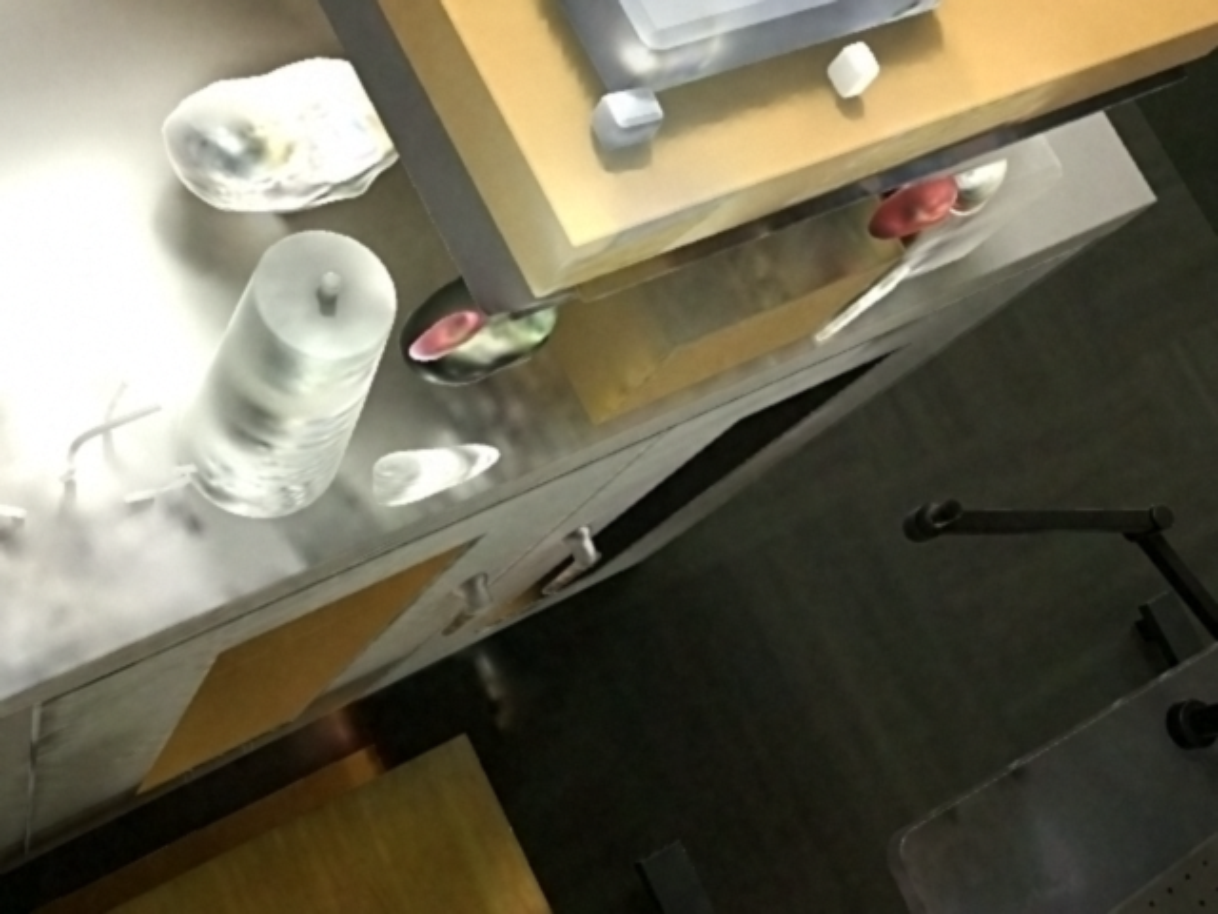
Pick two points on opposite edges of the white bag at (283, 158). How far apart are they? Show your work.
Actual size ≈ 7.5 cm
Edge pixels: (263, 76), (296, 211)
Size in pixels = sqrt((296 - 263)^2 + (211 - 76)^2) = 139 px
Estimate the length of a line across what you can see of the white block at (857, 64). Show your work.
Actual size ≈ 2.2 cm
Edge pixels: (835, 87), (871, 51)
Size in pixels = sqrt((871 - 835)^2 + (87 - 51)^2) = 51 px
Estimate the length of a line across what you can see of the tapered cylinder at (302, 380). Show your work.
Actual size ≈ 7.3 cm
Edge pixels: (221, 340), (361, 410)
Size in pixels = sqrt((361 - 221)^2 + (410 - 340)^2) = 157 px
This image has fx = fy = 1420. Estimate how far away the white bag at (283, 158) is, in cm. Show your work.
Depth = focal length * actual size / size in pixels = 1420 * 7.5 / 139 = 76.6 cm
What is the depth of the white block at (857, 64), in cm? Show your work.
Depth = focal length * actual size / size in pixels = 1420 * 2.2 / 51 = 61.3 cm
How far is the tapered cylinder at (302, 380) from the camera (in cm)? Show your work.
Depth = focal length * actual size / size in pixels = 1420 * 7.3 / 157 = 66.0 cm
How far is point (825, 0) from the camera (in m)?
0.608
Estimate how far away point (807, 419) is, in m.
1.355
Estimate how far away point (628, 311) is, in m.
0.785
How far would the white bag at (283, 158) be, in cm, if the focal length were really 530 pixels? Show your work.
Depth = focal length * actual size / size in pixels = 530 * 7.5 / 139 = 28.6 cm
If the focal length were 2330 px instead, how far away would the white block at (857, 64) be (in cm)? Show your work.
Depth = focal length * actual size / size in pixels = 2330 * 2.2 / 51 = 100.5 cm
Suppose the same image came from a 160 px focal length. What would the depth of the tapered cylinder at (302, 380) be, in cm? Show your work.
Depth = focal length * actual size / size in pixels = 160 * 7.3 / 157 = 7.4 cm
